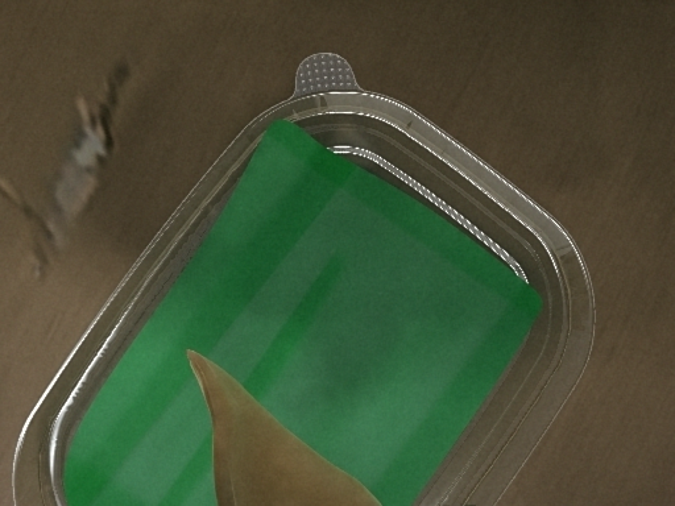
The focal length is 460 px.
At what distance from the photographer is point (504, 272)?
14.3 cm

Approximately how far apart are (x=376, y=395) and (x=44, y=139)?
12.7cm

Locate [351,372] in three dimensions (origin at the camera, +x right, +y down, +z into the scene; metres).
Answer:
(0.004, 0.036, 0.141)

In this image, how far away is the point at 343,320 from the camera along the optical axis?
5.54 inches

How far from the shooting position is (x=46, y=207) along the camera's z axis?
14.0 cm

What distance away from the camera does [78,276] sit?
141mm

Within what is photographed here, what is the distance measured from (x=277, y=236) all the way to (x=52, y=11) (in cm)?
9.5

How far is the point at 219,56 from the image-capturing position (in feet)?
0.463

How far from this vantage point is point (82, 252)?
14.1 cm

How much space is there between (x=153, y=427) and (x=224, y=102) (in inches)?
3.97

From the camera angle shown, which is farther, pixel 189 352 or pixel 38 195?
pixel 38 195

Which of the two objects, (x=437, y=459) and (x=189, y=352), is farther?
(x=437, y=459)

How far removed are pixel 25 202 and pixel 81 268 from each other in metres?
0.026

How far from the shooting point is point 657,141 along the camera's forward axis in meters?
0.148

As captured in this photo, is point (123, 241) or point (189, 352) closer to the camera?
point (189, 352)

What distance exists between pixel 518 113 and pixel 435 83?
2.8cm

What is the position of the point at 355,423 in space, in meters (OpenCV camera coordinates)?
(0.005, 0.052, 0.142)

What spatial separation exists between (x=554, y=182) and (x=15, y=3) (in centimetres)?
17.3

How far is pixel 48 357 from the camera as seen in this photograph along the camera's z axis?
0.141 meters

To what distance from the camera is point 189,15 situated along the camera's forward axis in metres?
0.140

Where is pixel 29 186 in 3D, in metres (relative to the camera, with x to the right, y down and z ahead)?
(-0.093, -0.020, 0.139)
